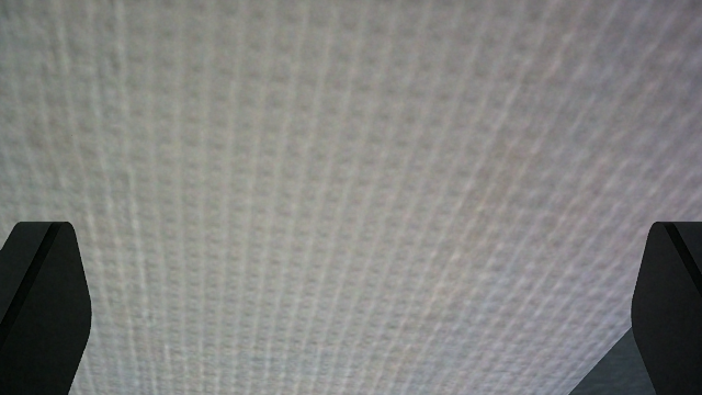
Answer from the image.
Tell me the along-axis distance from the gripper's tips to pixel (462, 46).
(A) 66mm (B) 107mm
(B) 107mm
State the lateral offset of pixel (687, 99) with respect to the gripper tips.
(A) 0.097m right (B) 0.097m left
(A) 0.097m right
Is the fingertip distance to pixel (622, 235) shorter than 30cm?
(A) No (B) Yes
(B) Yes
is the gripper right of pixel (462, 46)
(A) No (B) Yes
(A) No
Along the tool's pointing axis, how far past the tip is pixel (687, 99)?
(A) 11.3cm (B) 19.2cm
(A) 11.3cm
